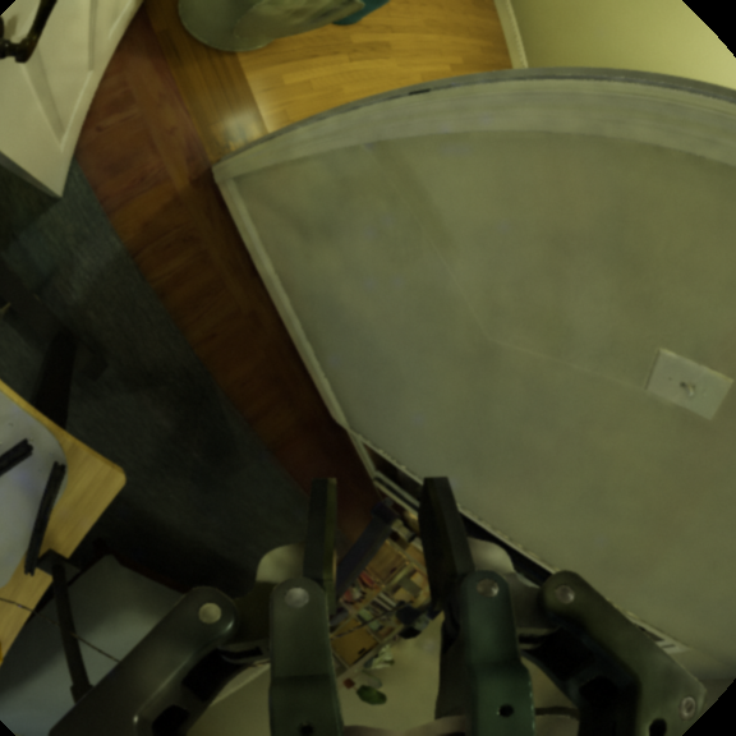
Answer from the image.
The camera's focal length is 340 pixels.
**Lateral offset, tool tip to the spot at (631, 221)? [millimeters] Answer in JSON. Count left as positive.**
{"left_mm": -313}

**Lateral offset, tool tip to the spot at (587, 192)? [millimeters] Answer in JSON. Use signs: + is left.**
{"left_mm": -269}

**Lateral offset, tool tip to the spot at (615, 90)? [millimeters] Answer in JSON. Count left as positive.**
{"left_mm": -255}

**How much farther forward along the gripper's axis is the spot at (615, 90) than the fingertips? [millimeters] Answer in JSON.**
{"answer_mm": 201}

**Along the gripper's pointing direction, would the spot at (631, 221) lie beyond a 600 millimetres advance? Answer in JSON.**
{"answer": false}

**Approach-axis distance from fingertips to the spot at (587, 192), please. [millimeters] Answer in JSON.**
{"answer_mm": 274}

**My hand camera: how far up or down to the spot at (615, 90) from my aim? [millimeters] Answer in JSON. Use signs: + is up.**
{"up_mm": 259}

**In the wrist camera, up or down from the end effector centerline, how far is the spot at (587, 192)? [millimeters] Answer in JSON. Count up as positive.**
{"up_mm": 148}

